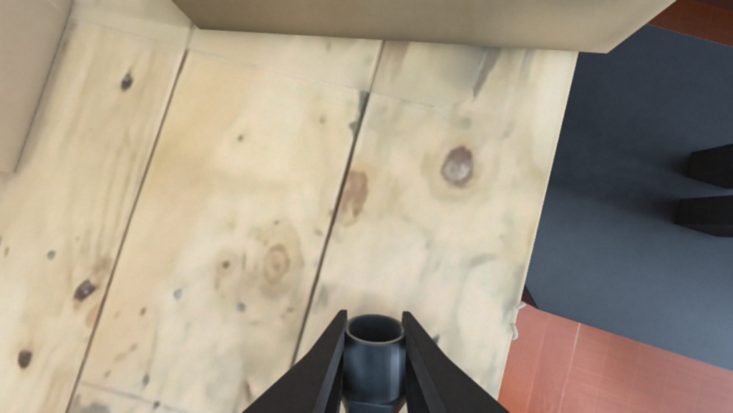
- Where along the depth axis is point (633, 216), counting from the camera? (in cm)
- ~46.0 cm
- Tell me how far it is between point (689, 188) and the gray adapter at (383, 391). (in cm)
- ~72.5 cm
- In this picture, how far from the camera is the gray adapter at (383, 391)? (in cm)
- ~8.4 cm
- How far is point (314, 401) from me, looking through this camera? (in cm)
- ~5.1 cm
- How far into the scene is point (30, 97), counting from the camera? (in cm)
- ~12.5 cm
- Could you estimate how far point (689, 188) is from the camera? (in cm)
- ~46.1 cm
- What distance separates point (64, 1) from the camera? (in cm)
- ~12.8 cm
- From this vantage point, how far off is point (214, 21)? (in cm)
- ~12.2 cm
